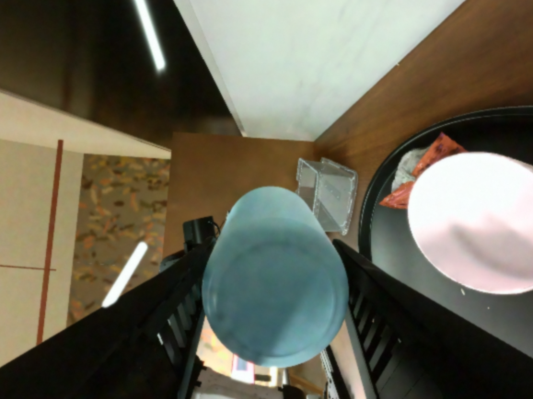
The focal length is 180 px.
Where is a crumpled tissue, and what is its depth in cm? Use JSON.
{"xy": [415, 157], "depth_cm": 24.6}
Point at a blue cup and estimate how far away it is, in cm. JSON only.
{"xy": [262, 260], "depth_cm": 6.4}
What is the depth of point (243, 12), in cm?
25.6
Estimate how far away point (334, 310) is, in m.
0.064
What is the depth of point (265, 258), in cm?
6.4
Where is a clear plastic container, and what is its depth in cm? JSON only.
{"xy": [354, 176], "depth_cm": 44.9}
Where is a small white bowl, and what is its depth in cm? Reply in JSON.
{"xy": [481, 243], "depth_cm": 18.0}
